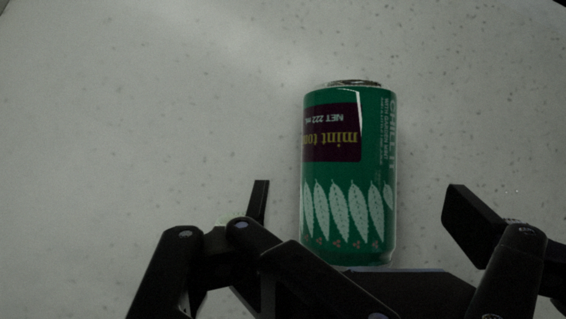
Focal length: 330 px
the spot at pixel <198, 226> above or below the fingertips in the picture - below
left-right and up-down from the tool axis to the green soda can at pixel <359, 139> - right: 0 in and up: 1 in
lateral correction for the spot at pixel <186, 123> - left: 4 in
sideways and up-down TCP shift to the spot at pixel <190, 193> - left: 4 in and down: 1 in
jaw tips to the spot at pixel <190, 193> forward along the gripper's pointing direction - 2 in
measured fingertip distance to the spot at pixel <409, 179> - 3 in
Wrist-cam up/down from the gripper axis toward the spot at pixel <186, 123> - up
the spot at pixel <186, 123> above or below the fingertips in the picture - above
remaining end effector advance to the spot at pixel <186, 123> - 3 in
